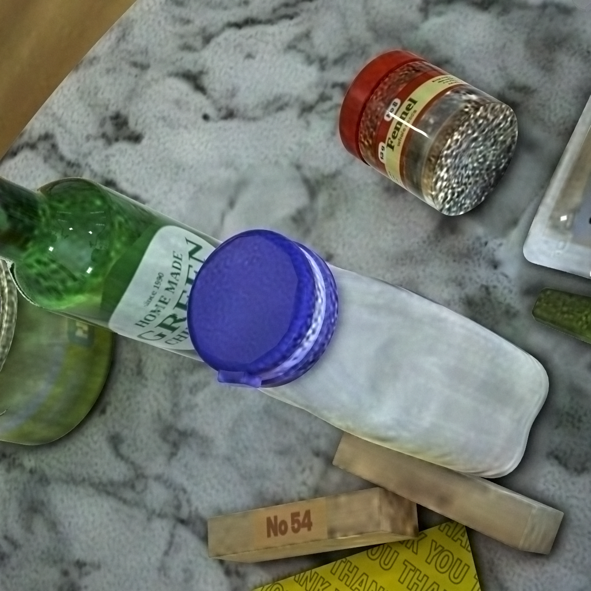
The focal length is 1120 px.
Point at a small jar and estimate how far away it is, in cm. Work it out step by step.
Position in the image: (474, 135)
Endpoints: (369, 96), (503, 176)
Apparent span = √((503 − 369)² + (176 − 96)²) = 156 px
Physical span ≈ 5.7 cm
Depth = focal length × physical span / apparent span = 1120 × 5.7 / 156 = 40.9 cm
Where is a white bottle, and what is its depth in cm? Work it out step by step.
Position in the image: (378, 382)
Endpoints: (379, 445), (444, 305)
Apparent span = √((444 − 379)² + (445 − 305)²) = 154 px
Physical span ≈ 4.3 cm
Depth = focal length × physical span / apparent span = 1120 × 4.3 / 154 = 31.3 cm
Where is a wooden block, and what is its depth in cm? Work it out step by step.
Position in the image: (240, 541)
Endpoints: (208, 540), (416, 509)
Apparent span = √((416 − 208)² + (540 − 509)²) = 210 px
Physical span ≈ 7.9 cm
Depth = focal length × physical span / apparent span = 1120 × 7.9 / 210 = 42.1 cm
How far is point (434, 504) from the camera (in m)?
0.366
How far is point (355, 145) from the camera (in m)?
0.410
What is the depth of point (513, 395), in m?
0.346
